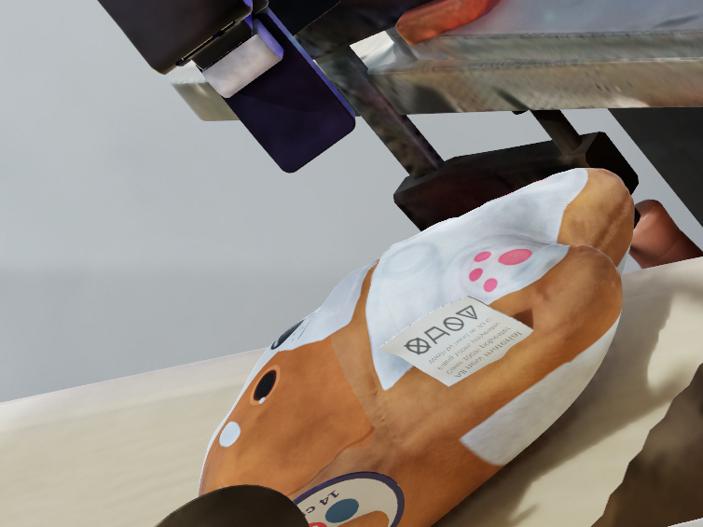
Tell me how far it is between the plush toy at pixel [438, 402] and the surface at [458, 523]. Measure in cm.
4.6
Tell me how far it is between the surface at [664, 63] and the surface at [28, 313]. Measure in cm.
112.3
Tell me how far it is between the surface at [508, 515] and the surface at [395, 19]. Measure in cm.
47.0
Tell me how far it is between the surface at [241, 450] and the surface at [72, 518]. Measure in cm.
21.0
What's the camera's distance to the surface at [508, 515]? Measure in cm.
106.5
